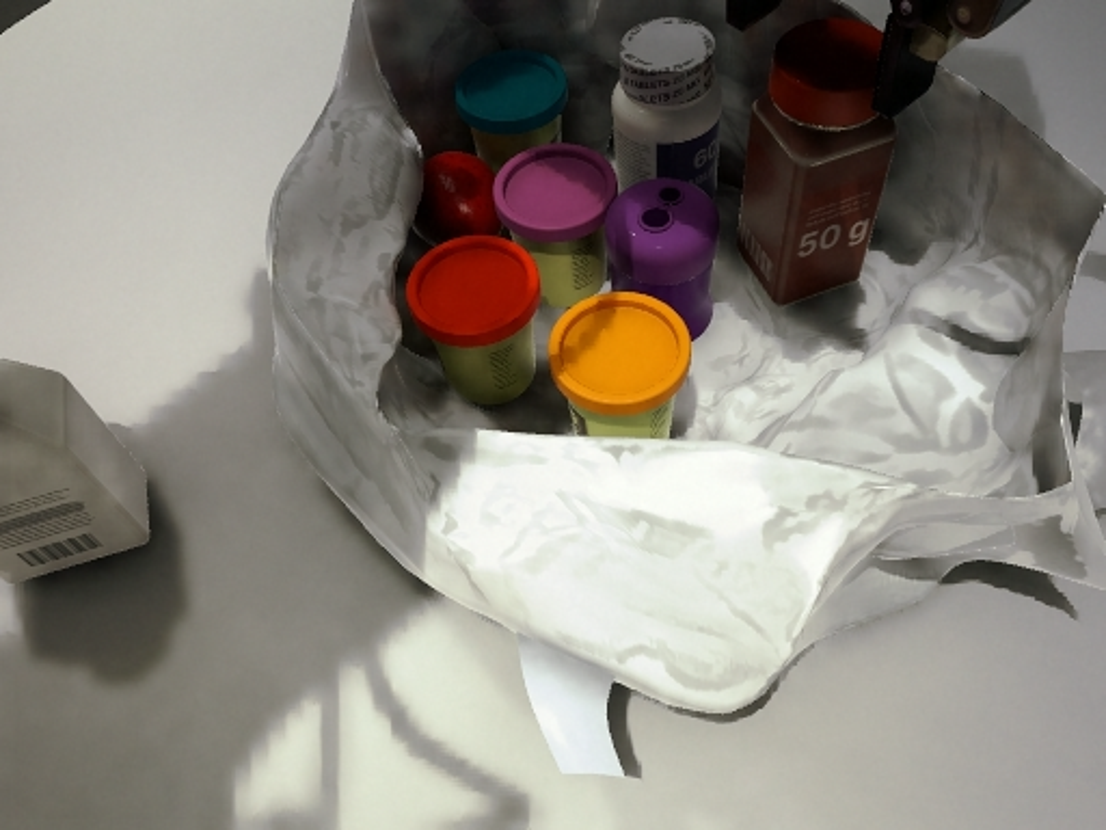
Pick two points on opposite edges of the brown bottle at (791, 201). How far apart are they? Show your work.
Physical size ~ 5.4 cm
Edge pixels: (743, 192), (874, 219)
Size in pixels = sqrt((874 - 743)**2 + (219 - 192)**2) = 134 px
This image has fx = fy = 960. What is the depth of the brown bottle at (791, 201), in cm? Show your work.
Distance = focal length * physical size / size in pixels = 960 * 5.4 / 134 = 38.7 cm
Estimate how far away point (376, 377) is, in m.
0.327
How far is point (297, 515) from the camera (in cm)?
37.7
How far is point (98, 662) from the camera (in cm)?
34.9
